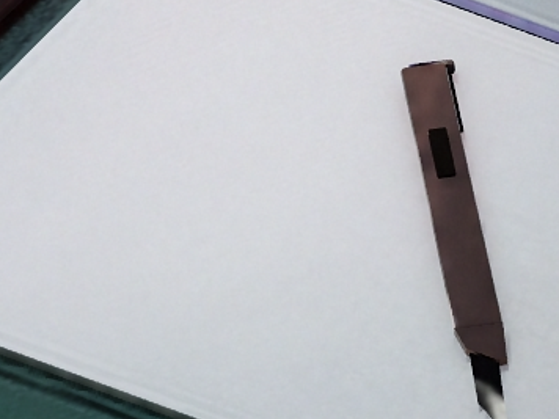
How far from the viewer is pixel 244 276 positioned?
113.6 centimetres

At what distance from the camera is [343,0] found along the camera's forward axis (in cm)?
123.3

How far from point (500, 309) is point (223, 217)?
95mm

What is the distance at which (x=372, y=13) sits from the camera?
1.227 m

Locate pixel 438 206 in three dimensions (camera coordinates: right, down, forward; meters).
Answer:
(0.048, -0.001, 1.145)

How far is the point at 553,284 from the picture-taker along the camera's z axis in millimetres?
1124

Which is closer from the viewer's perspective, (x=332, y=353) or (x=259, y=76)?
(x=332, y=353)

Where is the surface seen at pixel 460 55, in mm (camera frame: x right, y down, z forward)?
(57, -49, 1207)

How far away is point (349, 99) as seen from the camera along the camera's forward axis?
1.195 m

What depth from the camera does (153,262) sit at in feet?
3.752

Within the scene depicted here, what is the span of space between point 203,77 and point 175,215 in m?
0.066

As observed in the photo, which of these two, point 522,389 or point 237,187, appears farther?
point 237,187

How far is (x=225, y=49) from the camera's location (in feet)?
3.997

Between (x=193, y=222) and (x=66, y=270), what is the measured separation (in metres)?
0.043

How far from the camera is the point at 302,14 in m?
1.229

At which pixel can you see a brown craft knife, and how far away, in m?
(462, 226), 1.138 m

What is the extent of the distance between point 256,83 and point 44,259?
0.101 metres
